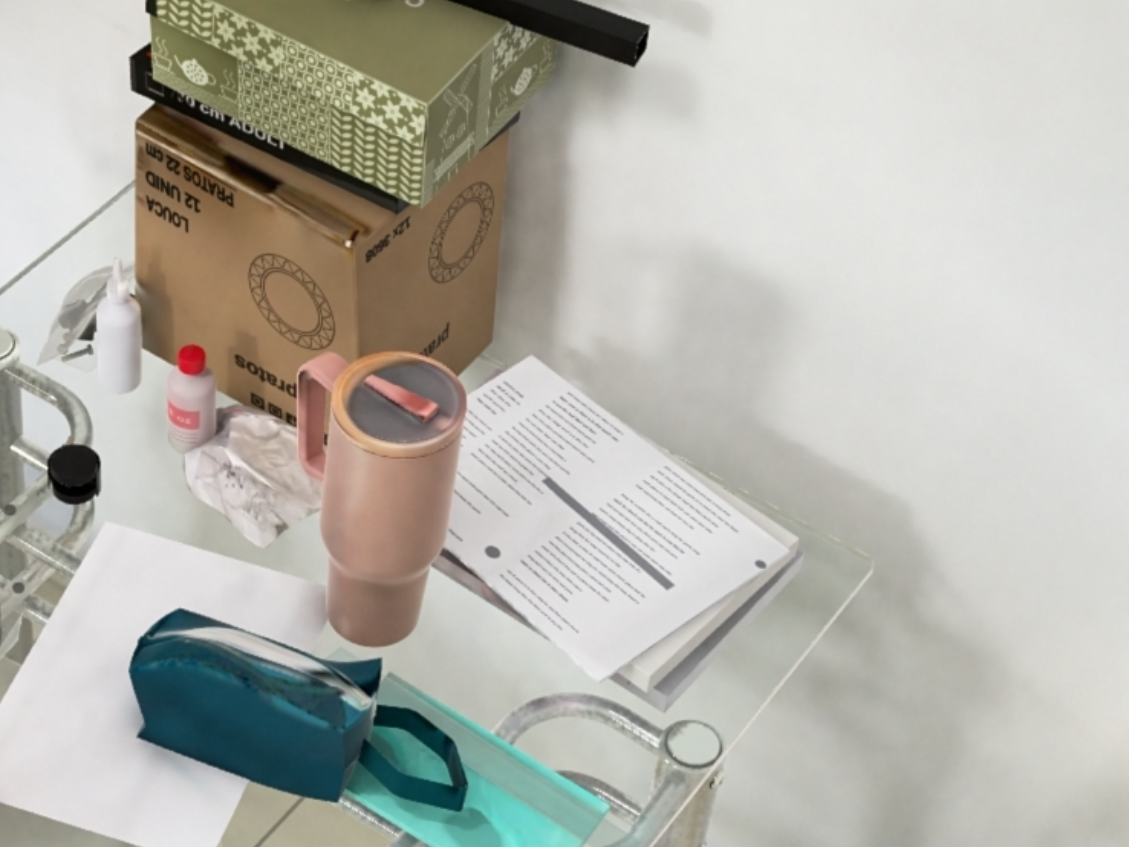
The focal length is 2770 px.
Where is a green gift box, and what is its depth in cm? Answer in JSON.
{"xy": [268, 6], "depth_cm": 214.3}
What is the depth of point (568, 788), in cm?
214.1
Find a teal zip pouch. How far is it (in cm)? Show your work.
Pixel: (233, 725)
Edges: (128, 674), (460, 756)
Size in pixels = √((460 − 128)² + (756 − 674)²) = 342 px
True size ≈ 26.1 cm
Depth = focal length × true size ÷ size in pixels = 2770 × 26.1 ÷ 342 = 211.4 cm
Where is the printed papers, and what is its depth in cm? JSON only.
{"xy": [678, 551], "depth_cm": 224.3}
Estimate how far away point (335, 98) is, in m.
2.124
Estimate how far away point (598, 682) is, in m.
2.147
